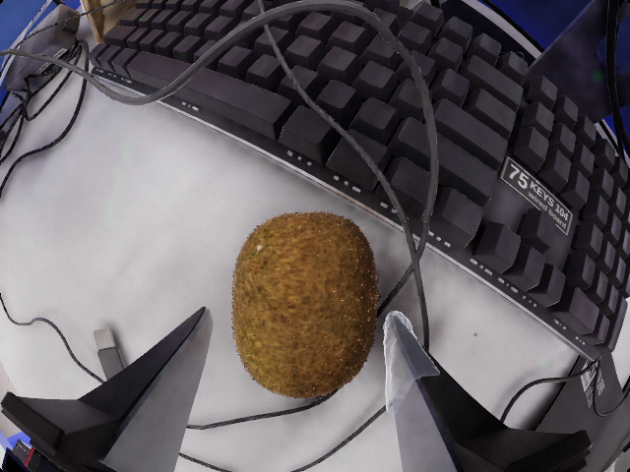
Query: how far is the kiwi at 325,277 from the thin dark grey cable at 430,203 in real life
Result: 4.0 cm.
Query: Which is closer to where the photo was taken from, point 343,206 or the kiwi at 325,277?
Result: The kiwi at 325,277.
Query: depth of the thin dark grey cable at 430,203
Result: 7.9 cm.
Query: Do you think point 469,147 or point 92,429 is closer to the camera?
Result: Point 92,429.
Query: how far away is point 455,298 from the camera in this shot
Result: 12.9 cm.
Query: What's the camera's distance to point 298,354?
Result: 7.5 cm.
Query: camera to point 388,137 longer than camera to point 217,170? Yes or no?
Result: No.
